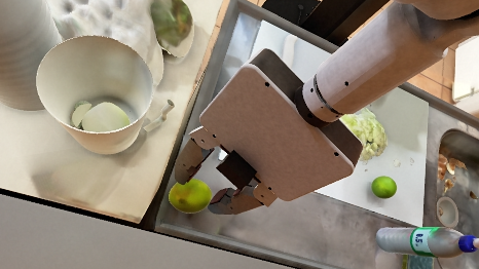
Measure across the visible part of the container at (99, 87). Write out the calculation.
Physical size: about 13.3 cm
Endpoints: (61, 126), (136, 51)
Size in pixels = sqrt((136 - 61)^2 + (126 - 51)^2) = 106 px
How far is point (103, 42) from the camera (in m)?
0.418
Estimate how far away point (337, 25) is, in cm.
125.0
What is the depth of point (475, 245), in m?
0.540
